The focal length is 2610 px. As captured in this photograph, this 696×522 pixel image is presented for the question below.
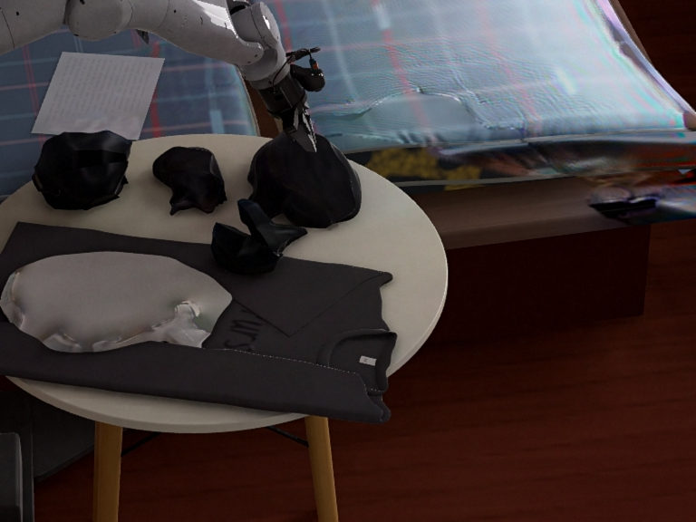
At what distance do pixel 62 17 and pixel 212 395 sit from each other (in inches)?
25.45

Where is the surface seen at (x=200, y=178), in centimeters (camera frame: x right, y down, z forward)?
(-25.6, -14.2, 453.9)

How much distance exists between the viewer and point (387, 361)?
13.683 ft

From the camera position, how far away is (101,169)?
4.48 metres

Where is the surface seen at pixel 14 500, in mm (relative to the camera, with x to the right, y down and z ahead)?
(-616, 442, 4824)

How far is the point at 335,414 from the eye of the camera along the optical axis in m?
4.06

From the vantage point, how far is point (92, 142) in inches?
177.68

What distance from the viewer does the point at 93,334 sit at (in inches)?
164.94

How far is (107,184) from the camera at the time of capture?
4486 millimetres

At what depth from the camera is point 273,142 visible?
455.8 centimetres

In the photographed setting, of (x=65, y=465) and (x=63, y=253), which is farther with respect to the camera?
(x=65, y=465)

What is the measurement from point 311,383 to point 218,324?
0.734 ft

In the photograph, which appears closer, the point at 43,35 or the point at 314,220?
the point at 43,35

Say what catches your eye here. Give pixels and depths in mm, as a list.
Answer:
- crumpled black cloth (198, 174): 4546 mm
- light grey cloth (141, 312): 4240 mm
- white printed paper sheet (101, 103): 5143 mm

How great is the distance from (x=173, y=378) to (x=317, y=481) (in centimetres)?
41.9

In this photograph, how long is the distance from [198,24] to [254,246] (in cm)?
38.2

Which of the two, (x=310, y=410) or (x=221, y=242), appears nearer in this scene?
(x=310, y=410)

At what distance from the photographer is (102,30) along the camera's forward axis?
4169 millimetres
